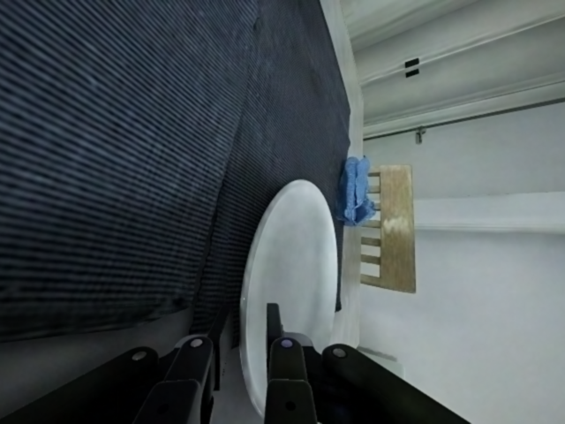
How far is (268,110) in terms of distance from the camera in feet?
0.601

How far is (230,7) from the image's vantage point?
139 millimetres

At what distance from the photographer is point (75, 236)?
0.218 ft

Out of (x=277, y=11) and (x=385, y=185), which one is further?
(x=385, y=185)

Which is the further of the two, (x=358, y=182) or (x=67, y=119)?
(x=358, y=182)

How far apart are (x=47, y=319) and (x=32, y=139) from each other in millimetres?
57

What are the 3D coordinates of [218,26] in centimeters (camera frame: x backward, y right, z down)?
(-12.9, -4.2, -11.9)

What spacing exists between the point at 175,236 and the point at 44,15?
0.089 meters

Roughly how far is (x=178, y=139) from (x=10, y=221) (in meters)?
0.068

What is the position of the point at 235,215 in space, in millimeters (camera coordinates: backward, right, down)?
(-142, -34, 2)

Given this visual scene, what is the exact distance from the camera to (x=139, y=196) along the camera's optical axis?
85 millimetres

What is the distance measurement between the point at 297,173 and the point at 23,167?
206 millimetres

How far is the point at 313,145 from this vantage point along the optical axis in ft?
0.928

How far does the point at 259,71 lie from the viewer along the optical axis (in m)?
0.172

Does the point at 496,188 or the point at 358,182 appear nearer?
the point at 358,182

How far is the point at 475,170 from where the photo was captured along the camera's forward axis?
5.049ft

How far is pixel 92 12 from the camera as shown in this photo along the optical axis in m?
0.072
